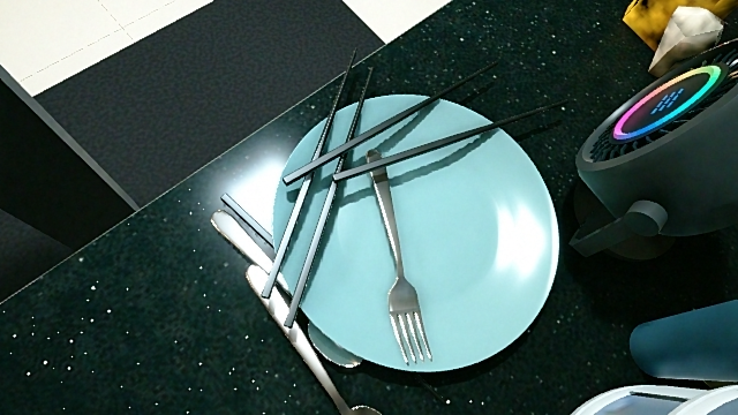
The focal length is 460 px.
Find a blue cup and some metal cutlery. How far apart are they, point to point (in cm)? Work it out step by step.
Blue cup: at (709, 338), depth: about 29.8 cm
Metal cutlery: at (255, 255), depth: about 36.2 cm
Difference across the image: about 31.4 cm
Depth difference = 36.2 - 29.8 = 6.4 cm
Total distance = sqrt(difference across the image^2 + depth difference^2) = sqrt(31.4^2 + 6.4^2) = 32.0 cm
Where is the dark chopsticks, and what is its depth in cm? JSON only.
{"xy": [354, 143], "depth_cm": 37.9}
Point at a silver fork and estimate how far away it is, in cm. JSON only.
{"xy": [398, 301], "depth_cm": 35.6}
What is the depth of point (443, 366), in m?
0.336
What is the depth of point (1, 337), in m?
0.329
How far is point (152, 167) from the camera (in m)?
1.277
